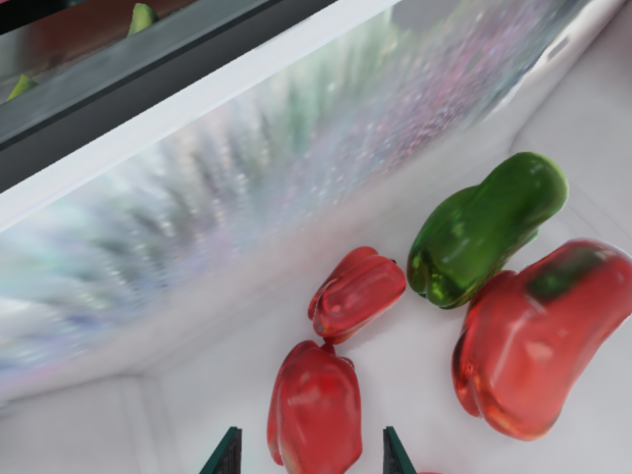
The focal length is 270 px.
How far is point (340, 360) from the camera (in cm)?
22.2
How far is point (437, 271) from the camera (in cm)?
21.4
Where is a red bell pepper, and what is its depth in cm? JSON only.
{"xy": [313, 428], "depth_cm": 18.4}
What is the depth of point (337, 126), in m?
0.123
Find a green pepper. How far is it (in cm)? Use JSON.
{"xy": [457, 248], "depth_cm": 21.2}
